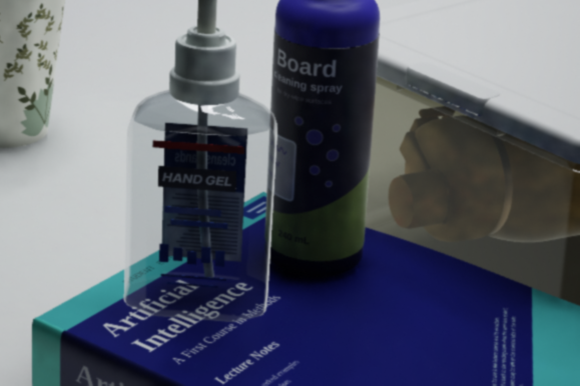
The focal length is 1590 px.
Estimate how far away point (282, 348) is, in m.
0.724
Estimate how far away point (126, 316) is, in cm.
74.5
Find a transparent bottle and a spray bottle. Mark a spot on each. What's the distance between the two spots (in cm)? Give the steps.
Transparent bottle: pixel (191, 165), depth ≈ 71.0 cm
Spray bottle: pixel (326, 87), depth ≈ 73.9 cm
Gap across the image ≈ 7.2 cm
Depth gap = 73.9 - 71.0 = 2.9 cm
Distance = √(gap across the image² + depth gap²) = √(7.2² + 2.9²) = 7.8 cm
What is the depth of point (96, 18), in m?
1.247
